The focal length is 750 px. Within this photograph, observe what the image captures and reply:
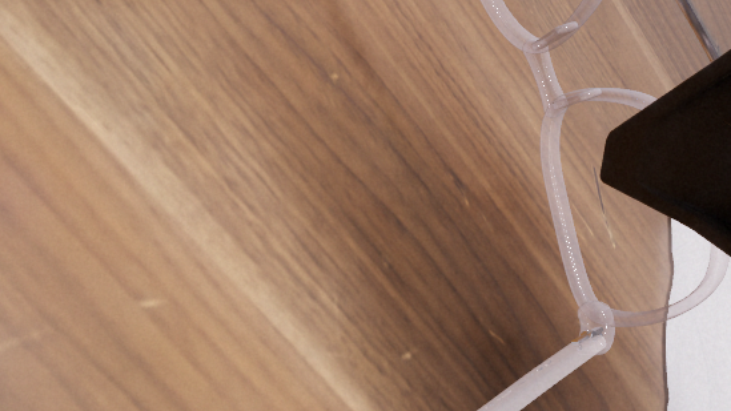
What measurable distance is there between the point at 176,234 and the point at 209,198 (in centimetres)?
1.5

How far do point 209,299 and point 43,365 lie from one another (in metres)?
0.045

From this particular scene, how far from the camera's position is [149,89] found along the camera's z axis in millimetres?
200

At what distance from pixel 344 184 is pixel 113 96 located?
0.077 meters

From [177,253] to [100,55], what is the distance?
0.178 ft

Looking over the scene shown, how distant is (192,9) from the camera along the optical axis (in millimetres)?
215

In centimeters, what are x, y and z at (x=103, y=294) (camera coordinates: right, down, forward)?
(-6.2, 2.1, 17.8)

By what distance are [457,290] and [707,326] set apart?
0.187 m

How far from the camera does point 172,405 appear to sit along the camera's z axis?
0.183 m

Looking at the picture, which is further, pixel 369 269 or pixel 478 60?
pixel 478 60

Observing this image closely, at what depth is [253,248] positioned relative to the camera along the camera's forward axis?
21.0 cm

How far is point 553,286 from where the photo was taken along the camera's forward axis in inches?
11.92

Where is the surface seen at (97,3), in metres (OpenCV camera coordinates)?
(-0.069, -0.052, 0.196)

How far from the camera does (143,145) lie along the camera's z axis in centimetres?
19.5

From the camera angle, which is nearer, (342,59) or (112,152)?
(112,152)

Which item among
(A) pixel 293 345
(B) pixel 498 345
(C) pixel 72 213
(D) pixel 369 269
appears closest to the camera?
(C) pixel 72 213

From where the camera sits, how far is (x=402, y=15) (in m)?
0.279

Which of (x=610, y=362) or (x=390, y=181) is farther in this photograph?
(x=610, y=362)

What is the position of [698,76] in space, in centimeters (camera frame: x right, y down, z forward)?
(6.5, -2.5, 14.7)

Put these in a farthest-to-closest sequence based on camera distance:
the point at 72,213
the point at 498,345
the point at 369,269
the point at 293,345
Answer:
the point at 498,345 → the point at 369,269 → the point at 293,345 → the point at 72,213

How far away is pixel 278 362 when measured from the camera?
0.207m

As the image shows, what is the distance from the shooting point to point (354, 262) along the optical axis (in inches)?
9.22

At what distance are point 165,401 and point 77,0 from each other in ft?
0.338
